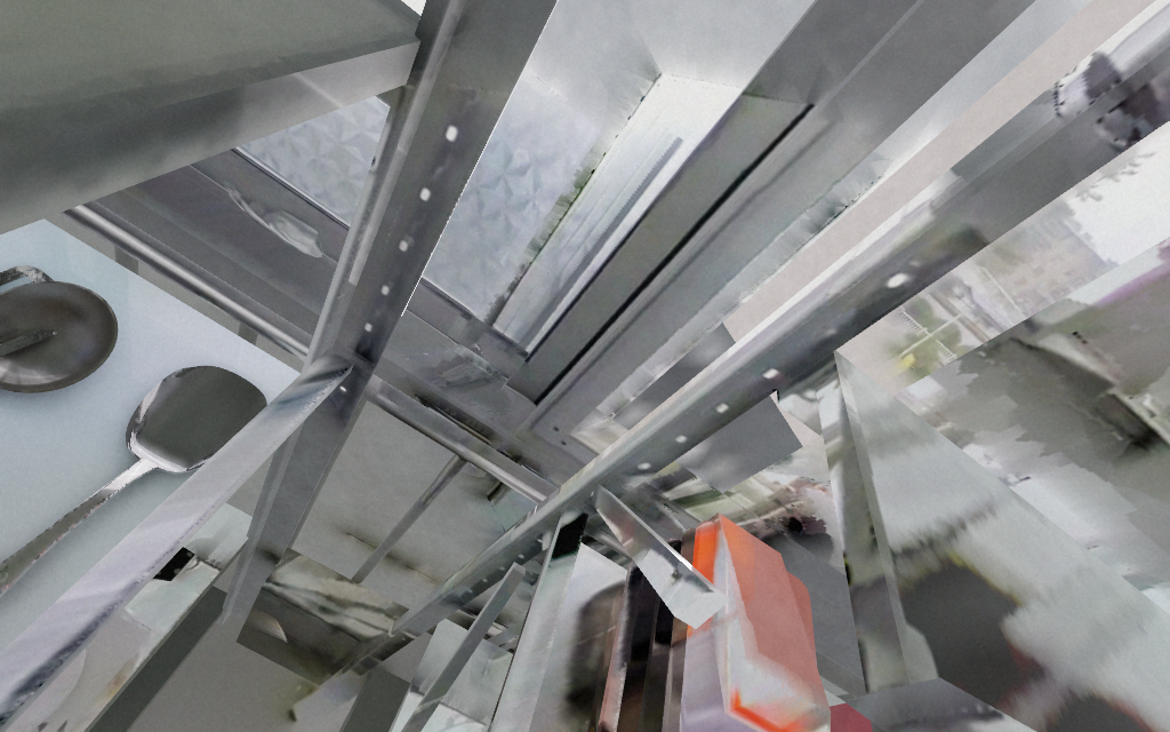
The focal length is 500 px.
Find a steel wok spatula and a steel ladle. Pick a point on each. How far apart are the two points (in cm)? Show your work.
Steel wok spatula: at (205, 411), depth: about 50.7 cm
Steel ladle: at (78, 323), depth: about 48.2 cm
Difference across the image: about 13.5 cm
Depth difference = 50.7 - 48.2 = 2.5 cm
Straight-line distance = sqrt(difference across the image^2 + depth difference^2) = sqrt(13.5^2 + 2.5^2) = 13.7 cm
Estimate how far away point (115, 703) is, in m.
1.005
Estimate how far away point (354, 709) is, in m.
1.204
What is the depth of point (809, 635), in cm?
56.0
